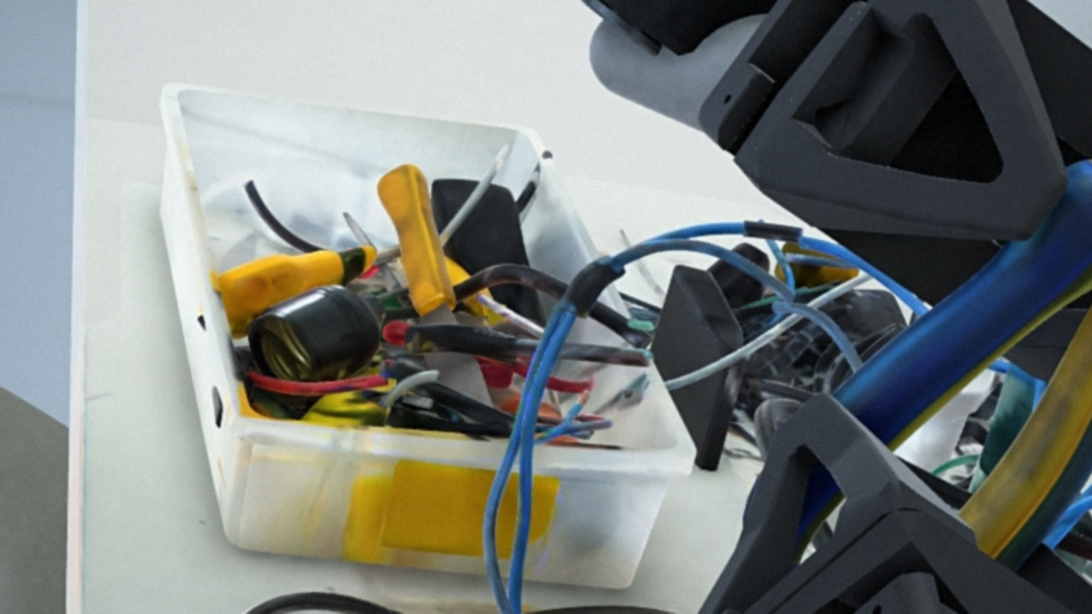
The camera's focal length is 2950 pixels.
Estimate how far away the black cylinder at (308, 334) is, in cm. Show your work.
Real size ≈ 4.7 cm
Edge pixels: (248, 334), (380, 334)
Size in the image = 380 - 248 = 132 px
Distance = focal length × real size / size in the image = 2950 × 4.7 / 132 = 105.0 cm
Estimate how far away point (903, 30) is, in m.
0.63
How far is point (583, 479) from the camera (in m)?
0.95
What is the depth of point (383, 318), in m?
1.02
